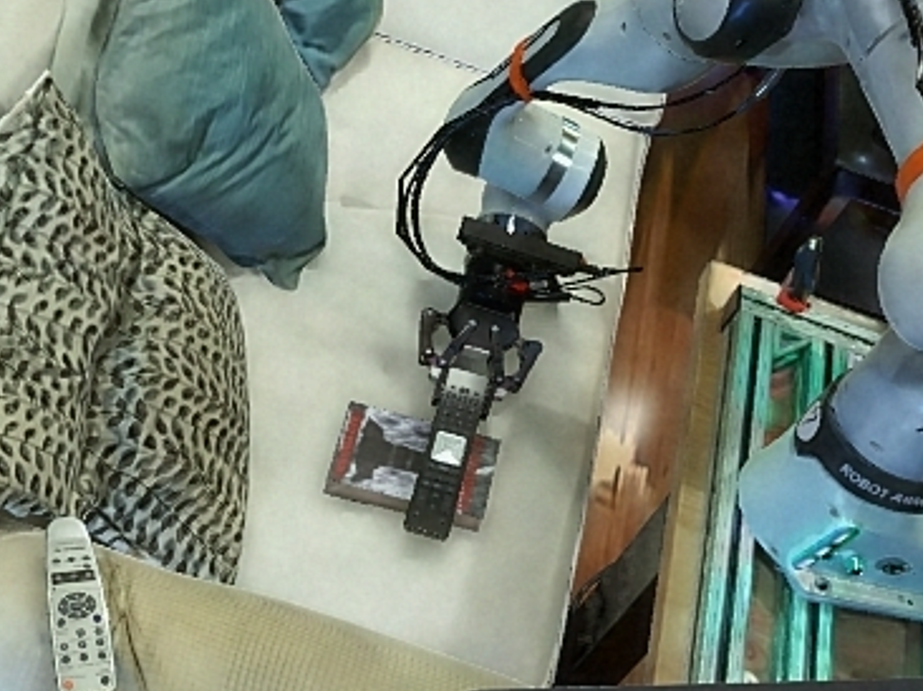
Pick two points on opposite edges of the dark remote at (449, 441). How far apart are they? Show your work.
Physical size ≈ 19.1 cm
Edges: (424, 536), (468, 371)
Size in pixels = √((468 - 424)² + (536 - 371)²) = 171 px
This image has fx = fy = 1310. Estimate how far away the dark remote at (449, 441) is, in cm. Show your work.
Distance = focal length × physical size / size in pixels = 1310 × 19.1 / 171 = 146.3 cm
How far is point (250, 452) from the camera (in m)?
1.413
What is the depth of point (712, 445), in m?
1.230
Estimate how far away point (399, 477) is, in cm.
139.4
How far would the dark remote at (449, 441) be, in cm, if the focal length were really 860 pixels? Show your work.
Distance = focal length × physical size / size in pixels = 860 × 19.1 / 171 = 96.1 cm
